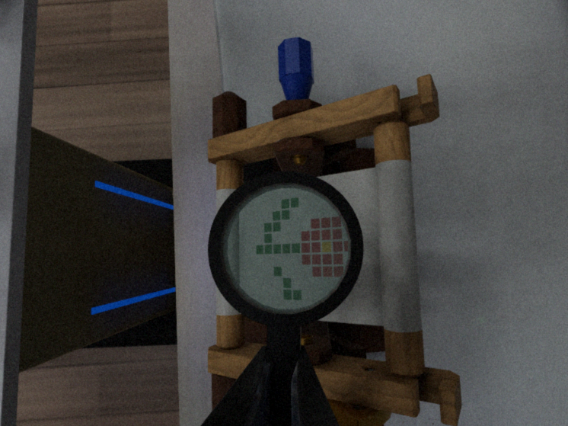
Input: How far off is the blue handled peg at x=288, y=61 from whoever took this picture?
Output: The camera is 6.6 inches from the blue handled peg at x=288, y=61.
Input: How far is it, along the gripper's heading, from the fingertips to the side bar at x=253, y=139?
Output: Estimated 3.9 inches.
Input: For alignment with the side bar at x=253, y=139, would you move the gripper left or right?
Output: left
